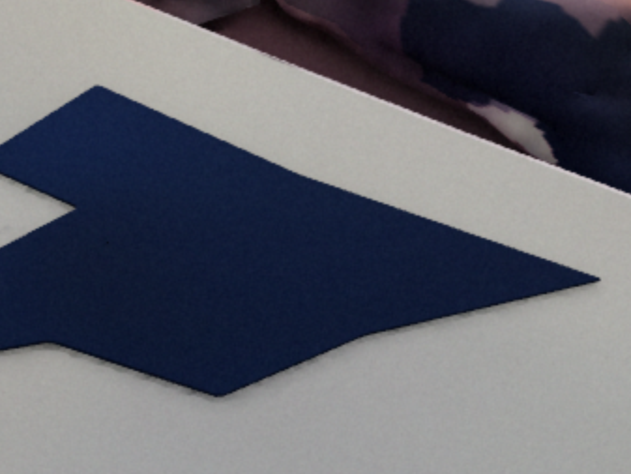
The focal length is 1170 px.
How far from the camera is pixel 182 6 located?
92.4 centimetres

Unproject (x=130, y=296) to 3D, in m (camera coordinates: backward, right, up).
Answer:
(-0.419, -0.067, -0.022)

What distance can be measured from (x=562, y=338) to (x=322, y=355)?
105 millimetres

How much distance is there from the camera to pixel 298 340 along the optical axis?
42.3 cm

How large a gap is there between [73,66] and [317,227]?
14.9 centimetres

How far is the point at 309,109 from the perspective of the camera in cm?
56.5

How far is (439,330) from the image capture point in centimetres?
45.1

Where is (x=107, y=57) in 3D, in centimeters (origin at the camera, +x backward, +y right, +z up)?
(-55.8, -9.9, 8.6)

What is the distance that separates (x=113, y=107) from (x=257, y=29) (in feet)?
1.498

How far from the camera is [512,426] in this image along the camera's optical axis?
1.369ft

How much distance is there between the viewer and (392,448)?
1.290ft

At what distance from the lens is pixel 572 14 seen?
87.7 centimetres

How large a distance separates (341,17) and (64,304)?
1.954 feet

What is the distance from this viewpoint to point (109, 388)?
383mm

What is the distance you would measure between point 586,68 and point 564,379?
478 mm

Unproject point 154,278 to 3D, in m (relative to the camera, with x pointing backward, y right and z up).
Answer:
(-0.431, -0.060, -0.015)

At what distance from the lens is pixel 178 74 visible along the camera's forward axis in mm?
562
